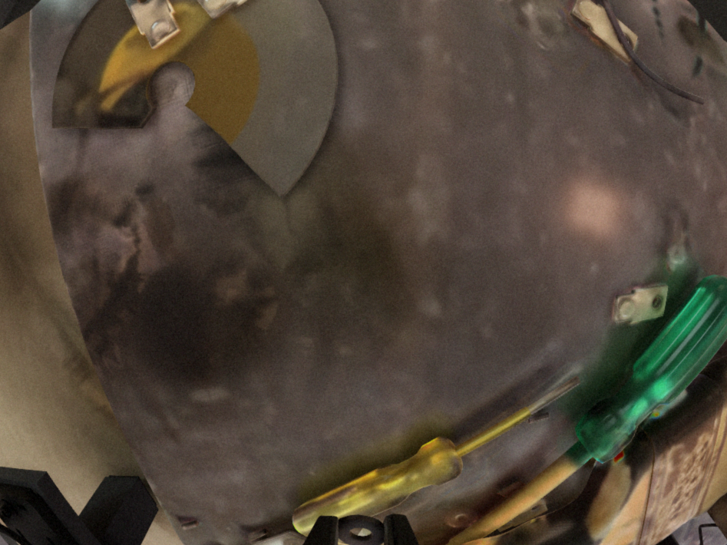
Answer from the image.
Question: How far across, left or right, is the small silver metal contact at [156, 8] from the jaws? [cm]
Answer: Left 6.4 centimetres.

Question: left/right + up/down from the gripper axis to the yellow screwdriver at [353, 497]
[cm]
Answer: Left 0.3 centimetres, down 2.9 centimetres.

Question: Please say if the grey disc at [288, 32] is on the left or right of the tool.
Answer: Left.

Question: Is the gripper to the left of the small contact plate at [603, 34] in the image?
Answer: Yes.

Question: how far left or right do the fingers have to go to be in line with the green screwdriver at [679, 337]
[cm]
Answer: Right 11.1 centimetres.

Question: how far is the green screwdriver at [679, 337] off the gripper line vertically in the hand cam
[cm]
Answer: Up 4.0 centimetres.

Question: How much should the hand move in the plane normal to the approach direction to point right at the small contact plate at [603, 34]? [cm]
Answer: Right 7.5 centimetres, up 13.7 centimetres.

